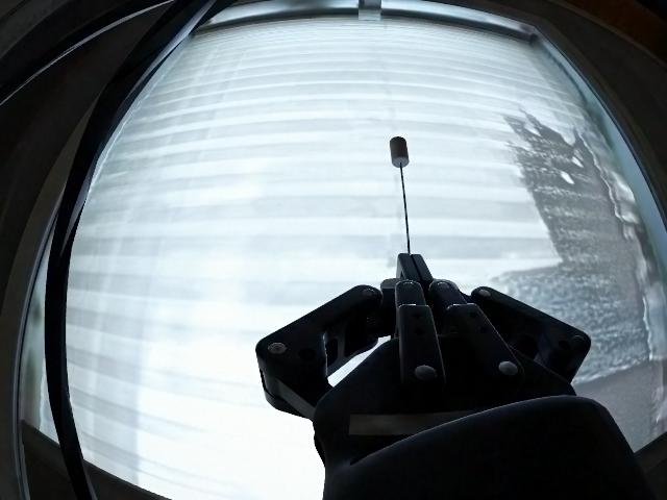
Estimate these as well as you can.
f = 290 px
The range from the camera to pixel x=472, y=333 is 84 mm.
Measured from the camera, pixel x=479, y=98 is 289 mm away.
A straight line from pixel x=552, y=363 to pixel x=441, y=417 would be 54 mm long.
